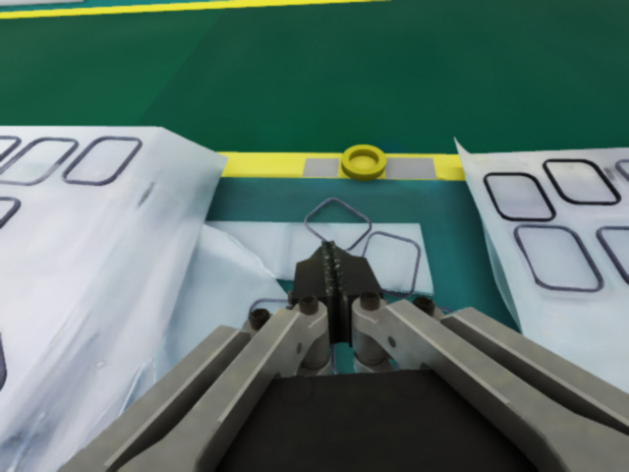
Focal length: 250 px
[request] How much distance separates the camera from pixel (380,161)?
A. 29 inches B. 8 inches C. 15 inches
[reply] B
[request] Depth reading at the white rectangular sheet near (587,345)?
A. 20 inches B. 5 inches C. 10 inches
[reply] B
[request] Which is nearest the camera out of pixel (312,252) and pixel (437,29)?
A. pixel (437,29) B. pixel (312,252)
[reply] B
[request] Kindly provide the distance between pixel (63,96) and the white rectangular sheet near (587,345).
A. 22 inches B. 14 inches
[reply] A
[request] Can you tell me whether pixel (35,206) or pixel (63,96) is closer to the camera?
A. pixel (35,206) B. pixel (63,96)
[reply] A
